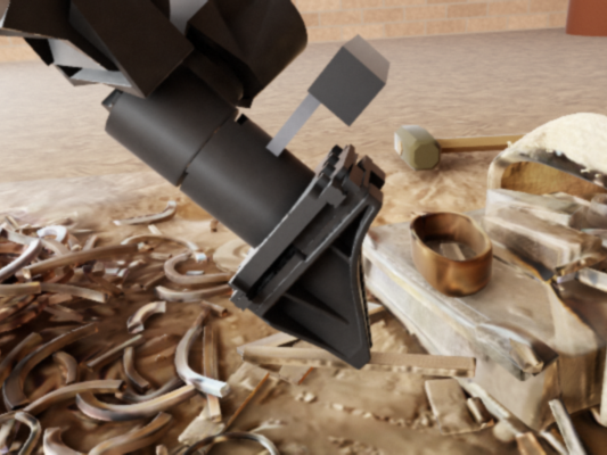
distance camera to the spot at [123, 97] (m) = 0.273
nearest pick (the spot at [14, 24], the flat tan rectangular plate @ [450, 403]) = spot at [14, 24]
line length the oval brown metal ring @ [444, 281] to the flat tan rectangular plate @ [450, 403] (m) = 0.089
Euclidean distance the spot at [252, 167] to the flat brown strip @ [377, 362] (m) = 0.149
the spot at [411, 415] observed depth (m) = 0.381
est. distance the spot at [123, 97] to the spot at [382, 127] (m) = 0.952
viewer distance to the spot at [338, 350] (m) = 0.332
